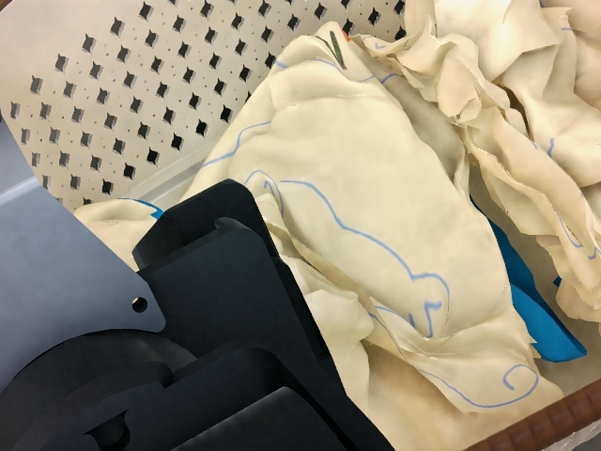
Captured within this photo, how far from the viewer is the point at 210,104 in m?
0.591

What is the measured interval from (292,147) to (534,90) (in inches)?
3.63

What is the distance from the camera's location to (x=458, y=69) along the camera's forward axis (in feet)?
1.645

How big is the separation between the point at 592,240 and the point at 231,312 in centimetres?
21.2

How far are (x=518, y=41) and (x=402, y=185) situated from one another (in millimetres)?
68

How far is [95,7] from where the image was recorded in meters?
0.507

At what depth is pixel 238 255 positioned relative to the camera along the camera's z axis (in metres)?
0.309

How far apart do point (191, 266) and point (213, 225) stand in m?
0.032

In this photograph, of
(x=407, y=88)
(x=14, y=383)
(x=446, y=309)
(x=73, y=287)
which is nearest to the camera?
(x=14, y=383)

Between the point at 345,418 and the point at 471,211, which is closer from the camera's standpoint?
the point at 345,418

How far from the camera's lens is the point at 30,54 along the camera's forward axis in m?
0.498

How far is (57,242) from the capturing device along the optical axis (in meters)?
0.291

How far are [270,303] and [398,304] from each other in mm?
186

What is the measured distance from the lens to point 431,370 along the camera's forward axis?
0.487 m

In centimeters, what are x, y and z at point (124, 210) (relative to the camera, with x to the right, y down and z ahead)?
(-6.9, -0.6, 54.9)

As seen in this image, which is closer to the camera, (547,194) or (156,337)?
(156,337)

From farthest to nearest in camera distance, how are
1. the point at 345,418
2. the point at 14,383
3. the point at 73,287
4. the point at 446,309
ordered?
the point at 446,309
the point at 73,287
the point at 14,383
the point at 345,418

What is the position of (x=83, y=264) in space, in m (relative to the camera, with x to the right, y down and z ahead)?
(-0.045, 0.008, 0.293)

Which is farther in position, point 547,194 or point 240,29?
point 240,29

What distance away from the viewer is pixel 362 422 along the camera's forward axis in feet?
0.766

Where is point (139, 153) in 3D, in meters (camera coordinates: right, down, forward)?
(-0.067, -0.030, 0.584)

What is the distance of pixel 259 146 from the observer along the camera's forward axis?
51.8 centimetres

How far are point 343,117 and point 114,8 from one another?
9.4 centimetres
